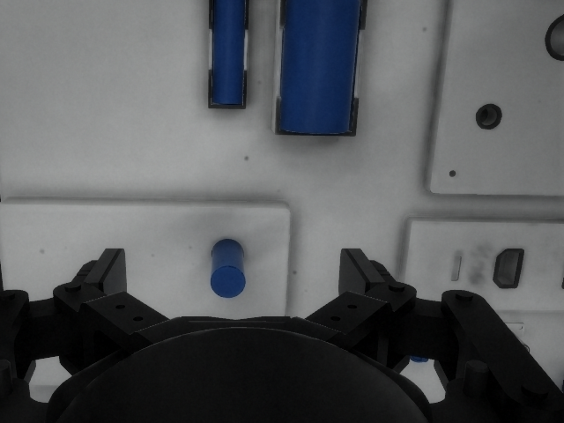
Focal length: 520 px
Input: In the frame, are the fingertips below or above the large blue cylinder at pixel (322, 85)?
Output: below
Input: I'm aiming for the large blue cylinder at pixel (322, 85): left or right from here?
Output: right
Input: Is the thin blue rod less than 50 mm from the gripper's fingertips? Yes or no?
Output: no
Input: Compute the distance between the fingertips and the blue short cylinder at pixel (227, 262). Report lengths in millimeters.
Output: about 25 mm
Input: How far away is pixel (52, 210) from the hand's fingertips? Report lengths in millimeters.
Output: about 107 mm
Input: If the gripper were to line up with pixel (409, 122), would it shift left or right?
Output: right
